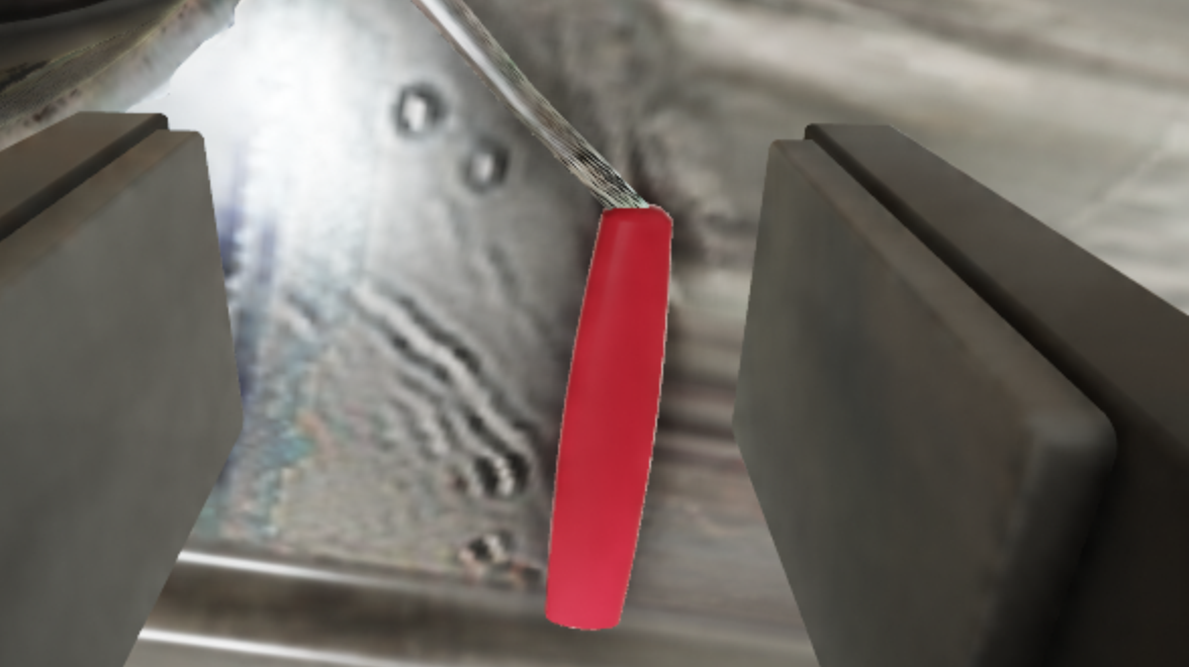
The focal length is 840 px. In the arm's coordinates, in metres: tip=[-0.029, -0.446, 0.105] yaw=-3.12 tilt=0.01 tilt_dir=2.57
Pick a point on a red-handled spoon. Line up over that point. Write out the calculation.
Red-handled spoon: at (589, 558)
Going straight down, the gripper lands at: (500, 141)
Offset right in the image: about 0.014 m
Offset up in the image: about -0.063 m
Image right, in the arm's axes = (cos(yaw), sin(yaw)) = (cos(-3.12), sin(-3.12)) = (-1.000, -0.022)
Image up, in the arm's axes = (-sin(yaw), cos(yaw)) = (0.022, -1.000)
Move = offset right * image right + offset up * image up = 0.014 * (-1.000, -0.022) + (-0.063) * (0.022, -1.000) = (-0.015, 0.063) m
Goal = tip + move = (-0.029, -0.446) + (-0.015, 0.063) = (-0.044, -0.383) m
Length of the move = sqrt((-0.015)^2 + 0.063^2) = 0.065 m
Lined up to begin with (within 0.02 m)? 0.065 >= 0.02, so no
